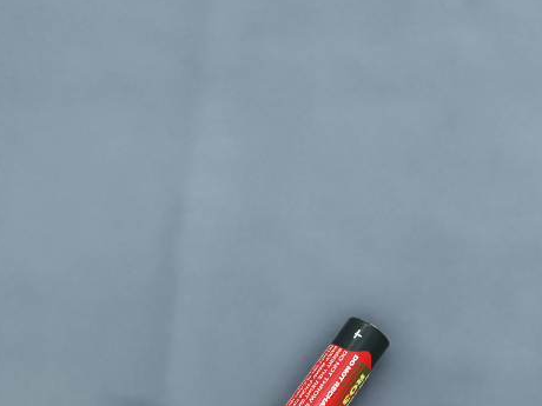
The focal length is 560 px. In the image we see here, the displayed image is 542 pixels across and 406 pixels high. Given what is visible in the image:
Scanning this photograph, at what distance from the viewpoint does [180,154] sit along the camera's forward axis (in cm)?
14.9

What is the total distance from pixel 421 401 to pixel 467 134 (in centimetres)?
6.7

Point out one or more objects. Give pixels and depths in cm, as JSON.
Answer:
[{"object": "red battery", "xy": [355, 354], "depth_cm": 11.0}]

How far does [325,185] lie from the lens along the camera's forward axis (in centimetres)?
14.1

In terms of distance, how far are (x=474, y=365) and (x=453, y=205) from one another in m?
0.038

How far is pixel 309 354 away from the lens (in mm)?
121

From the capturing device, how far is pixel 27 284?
13.4 cm

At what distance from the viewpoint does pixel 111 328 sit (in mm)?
127

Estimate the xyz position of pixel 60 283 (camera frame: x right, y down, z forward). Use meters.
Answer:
(-0.052, 0.020, 0.134)

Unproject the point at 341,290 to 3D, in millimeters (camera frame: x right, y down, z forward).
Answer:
(16, 21, 128)

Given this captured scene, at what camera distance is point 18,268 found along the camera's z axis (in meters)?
0.136

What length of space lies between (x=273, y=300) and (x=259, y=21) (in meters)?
0.082

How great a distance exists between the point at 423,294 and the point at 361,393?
0.027 m

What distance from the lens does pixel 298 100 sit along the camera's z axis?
15.3 cm

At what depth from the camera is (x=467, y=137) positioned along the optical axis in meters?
0.144
